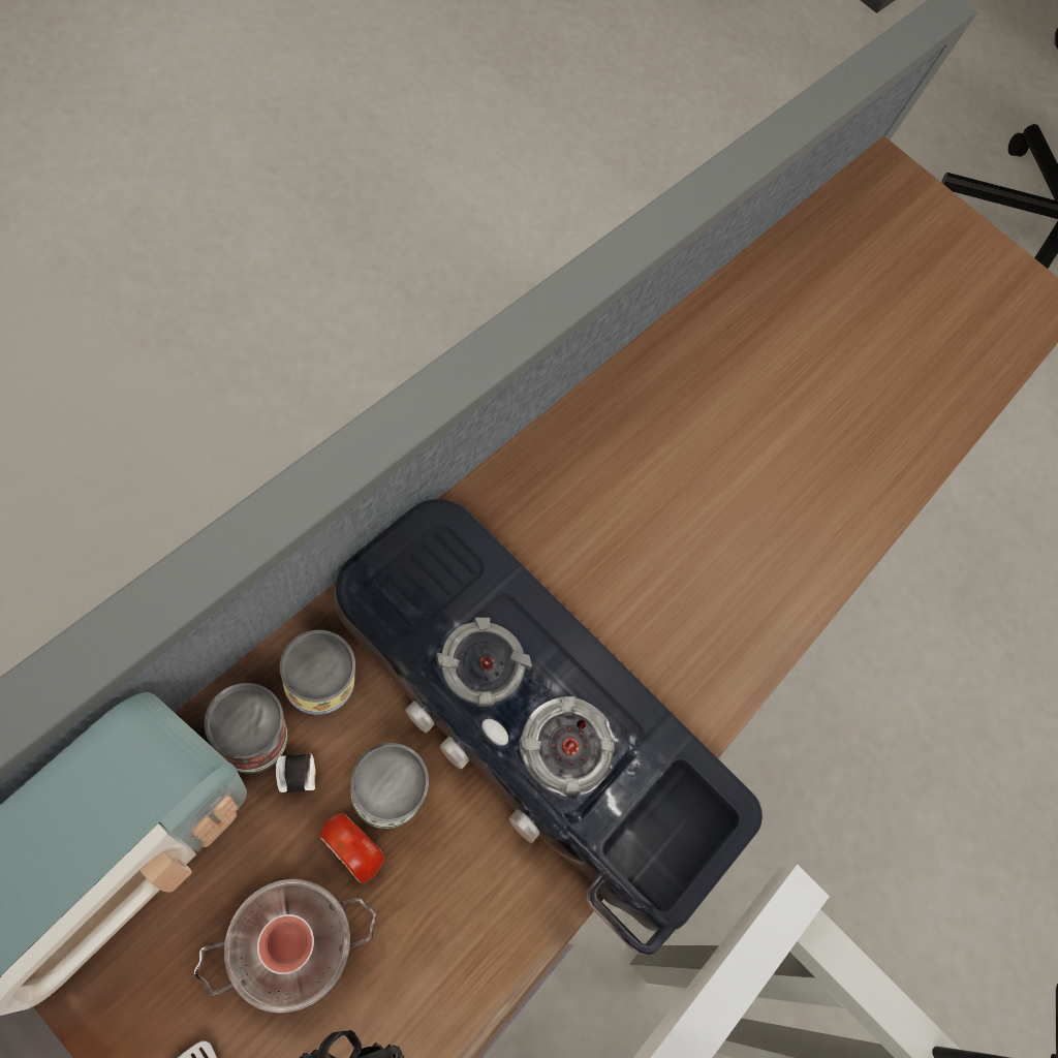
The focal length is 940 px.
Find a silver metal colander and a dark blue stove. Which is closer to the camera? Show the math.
Silver metal colander: pixel (252, 991), depth ≈ 74.0 cm
Dark blue stove: pixel (588, 769), depth ≈ 83.9 cm
Depths: 74.0 < 83.9
Closer: silver metal colander
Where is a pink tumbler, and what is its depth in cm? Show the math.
Location: (292, 943)
Endpoints: (257, 944), (313, 944)
Span in pixels = 313 - 257 = 56 px
Real span ≈ 4.3 cm
Distance from the camera = focal length · real span / span in pixels = 940 · 4.3 / 56 = 72.2 cm
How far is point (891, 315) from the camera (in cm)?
119.0
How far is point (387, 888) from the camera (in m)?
0.813
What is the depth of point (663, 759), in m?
0.856
